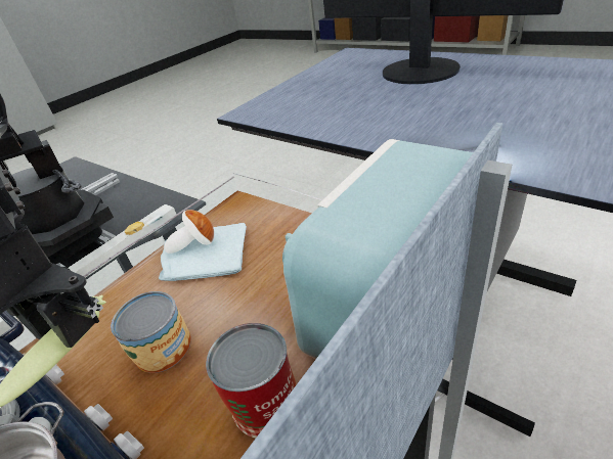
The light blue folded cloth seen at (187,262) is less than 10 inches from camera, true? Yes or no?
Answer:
no
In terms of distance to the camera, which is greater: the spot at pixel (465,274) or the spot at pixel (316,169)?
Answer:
the spot at pixel (316,169)
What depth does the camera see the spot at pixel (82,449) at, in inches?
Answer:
12.7 inches
